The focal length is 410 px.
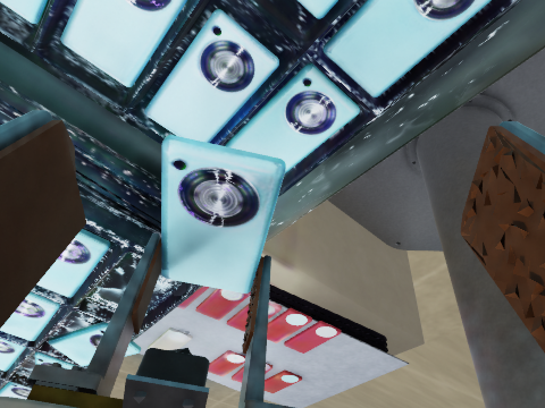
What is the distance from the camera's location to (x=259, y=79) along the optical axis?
0.29 m

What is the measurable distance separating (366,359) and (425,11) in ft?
2.68

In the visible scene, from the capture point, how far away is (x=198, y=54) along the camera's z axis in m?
0.29

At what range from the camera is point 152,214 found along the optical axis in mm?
371

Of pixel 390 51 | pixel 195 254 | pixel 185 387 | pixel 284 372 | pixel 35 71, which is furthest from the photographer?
pixel 284 372

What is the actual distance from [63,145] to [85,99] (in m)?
0.29

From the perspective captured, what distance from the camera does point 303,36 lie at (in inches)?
10.74

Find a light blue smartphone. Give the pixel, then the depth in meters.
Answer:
(212,61), 0.288 meters

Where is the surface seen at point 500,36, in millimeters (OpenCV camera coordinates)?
(153, -112, 272)

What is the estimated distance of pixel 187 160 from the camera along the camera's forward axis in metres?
0.18

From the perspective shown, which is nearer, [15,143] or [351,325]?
[15,143]

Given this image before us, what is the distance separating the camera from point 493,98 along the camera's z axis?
2.329 feet

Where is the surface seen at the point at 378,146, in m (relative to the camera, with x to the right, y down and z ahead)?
(0.089, -0.048, 0.342)

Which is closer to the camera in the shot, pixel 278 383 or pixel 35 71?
pixel 35 71

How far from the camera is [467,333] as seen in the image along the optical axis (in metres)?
0.50

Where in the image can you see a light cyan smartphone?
[208, 219]

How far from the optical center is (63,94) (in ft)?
1.10

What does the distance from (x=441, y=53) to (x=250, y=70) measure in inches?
5.10

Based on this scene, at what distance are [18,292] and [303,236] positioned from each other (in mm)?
818
